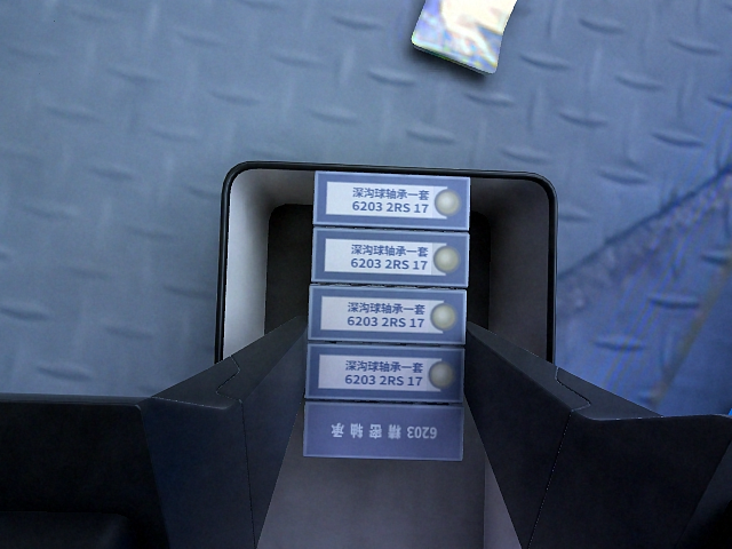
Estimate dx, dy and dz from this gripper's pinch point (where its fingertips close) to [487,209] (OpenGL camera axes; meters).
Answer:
(0.045, 0.045, -0.031)

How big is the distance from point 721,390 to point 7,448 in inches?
8.82

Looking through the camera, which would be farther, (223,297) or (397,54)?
(397,54)

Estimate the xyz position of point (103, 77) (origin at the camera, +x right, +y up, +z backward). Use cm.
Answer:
(-11.0, 8.3, -14.6)

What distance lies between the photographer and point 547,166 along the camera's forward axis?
5.98 inches

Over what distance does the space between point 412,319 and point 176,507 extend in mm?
69

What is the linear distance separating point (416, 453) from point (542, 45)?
0.565 ft

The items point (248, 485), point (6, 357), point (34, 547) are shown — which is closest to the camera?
point (34, 547)

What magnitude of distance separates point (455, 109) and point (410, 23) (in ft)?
0.138

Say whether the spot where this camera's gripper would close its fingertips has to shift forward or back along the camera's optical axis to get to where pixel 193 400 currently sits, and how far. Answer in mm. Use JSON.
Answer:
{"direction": "back", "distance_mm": 54}

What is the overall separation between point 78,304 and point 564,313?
204mm

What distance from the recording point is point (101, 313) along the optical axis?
14.4 cm

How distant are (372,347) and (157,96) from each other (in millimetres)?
139

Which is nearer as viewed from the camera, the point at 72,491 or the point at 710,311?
the point at 72,491

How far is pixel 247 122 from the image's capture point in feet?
0.485

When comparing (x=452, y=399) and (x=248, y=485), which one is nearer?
(x=248, y=485)

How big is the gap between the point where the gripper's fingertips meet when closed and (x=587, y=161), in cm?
12.2

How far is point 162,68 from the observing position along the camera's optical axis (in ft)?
0.483

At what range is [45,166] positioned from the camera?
0.145 metres

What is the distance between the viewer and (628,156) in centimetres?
15.3

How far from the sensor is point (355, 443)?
9.8 centimetres

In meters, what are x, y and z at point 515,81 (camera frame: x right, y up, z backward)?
(0.065, 0.084, -0.152)

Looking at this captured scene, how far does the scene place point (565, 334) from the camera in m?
0.150

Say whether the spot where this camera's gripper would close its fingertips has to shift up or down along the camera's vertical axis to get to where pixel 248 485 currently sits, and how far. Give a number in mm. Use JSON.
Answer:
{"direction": "down", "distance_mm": 20}

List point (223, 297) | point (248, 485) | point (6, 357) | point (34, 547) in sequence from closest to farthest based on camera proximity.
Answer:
point (34, 547), point (248, 485), point (223, 297), point (6, 357)

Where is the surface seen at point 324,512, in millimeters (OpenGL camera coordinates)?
(-17, -97, -142)

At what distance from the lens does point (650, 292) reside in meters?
0.151
